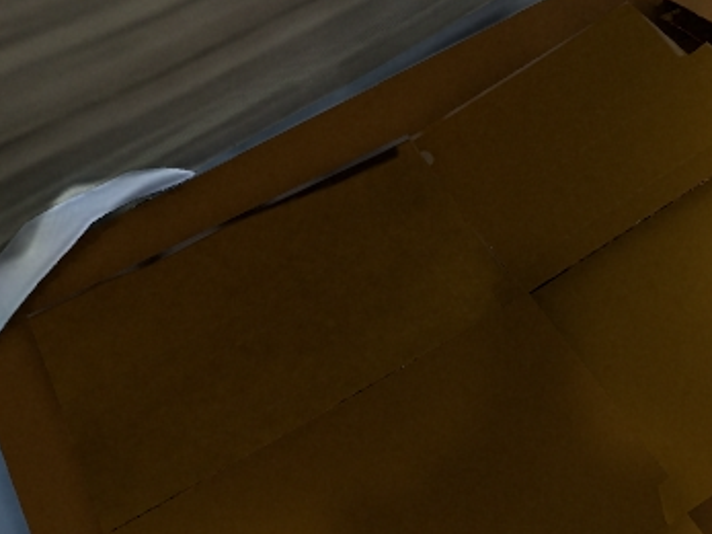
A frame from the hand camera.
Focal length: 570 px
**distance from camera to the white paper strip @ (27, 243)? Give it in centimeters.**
21.3 cm

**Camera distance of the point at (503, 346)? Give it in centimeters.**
18.9 cm

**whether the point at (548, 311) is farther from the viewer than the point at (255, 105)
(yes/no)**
no

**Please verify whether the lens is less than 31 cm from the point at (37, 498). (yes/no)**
yes

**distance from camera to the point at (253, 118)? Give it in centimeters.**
24.4 cm

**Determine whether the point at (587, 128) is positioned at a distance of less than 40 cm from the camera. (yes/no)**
yes

